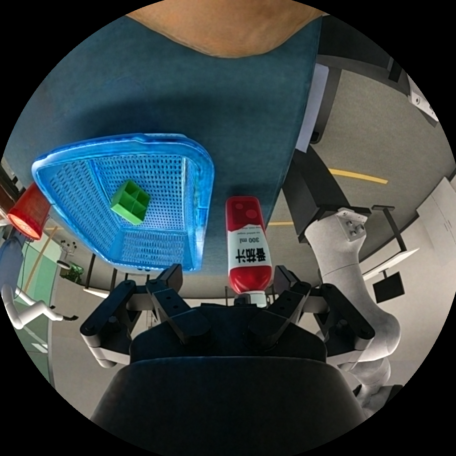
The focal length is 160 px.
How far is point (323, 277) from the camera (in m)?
0.357
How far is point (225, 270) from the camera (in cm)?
74.6
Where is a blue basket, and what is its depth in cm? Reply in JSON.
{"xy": [201, 171], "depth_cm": 14.7}
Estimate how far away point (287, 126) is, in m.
0.200
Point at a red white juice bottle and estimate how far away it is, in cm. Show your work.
Pixel: (238, 219)
Edge pixels: (227, 245), (267, 243)
Apparent size = √((267 − 227)² + (245 − 243)²) = 40 px
Physical size ≈ 6.1 cm
Depth = focal length × physical size / apparent size = 160 × 6.1 / 40 = 24.4 cm
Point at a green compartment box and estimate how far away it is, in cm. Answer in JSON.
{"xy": [123, 204], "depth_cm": 27.1}
